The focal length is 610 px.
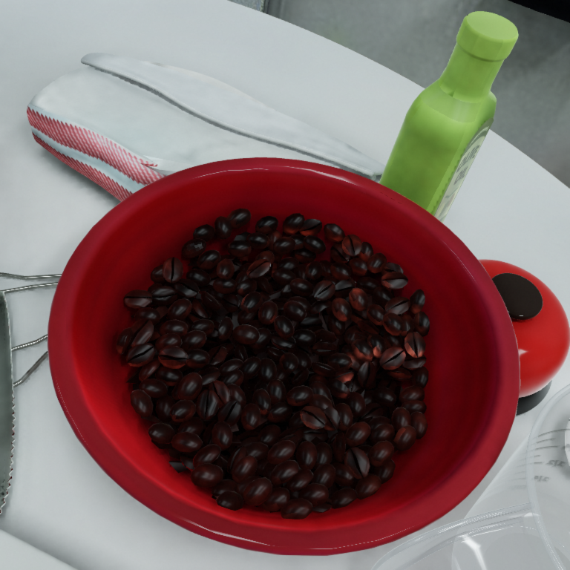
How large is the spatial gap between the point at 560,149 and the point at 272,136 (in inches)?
37.83

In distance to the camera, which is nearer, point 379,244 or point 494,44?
point 494,44

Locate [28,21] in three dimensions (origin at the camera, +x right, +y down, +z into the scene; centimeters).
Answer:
(-16.7, -17.2, 39.9)

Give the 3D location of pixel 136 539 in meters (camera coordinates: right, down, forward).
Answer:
(-0.052, 0.089, 0.214)

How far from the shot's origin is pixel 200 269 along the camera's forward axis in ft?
0.870

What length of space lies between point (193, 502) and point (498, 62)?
19.5 cm

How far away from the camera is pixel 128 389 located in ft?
0.755

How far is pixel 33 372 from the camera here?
24.7 cm

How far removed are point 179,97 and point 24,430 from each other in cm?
18.8

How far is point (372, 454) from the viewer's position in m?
0.218

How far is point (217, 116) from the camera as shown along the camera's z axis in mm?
323

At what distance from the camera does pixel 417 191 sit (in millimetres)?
279

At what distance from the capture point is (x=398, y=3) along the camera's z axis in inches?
42.11

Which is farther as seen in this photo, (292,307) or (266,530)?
(292,307)

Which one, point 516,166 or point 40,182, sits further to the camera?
point 516,166

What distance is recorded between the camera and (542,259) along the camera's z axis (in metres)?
0.331

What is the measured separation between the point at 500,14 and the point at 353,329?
937 millimetres
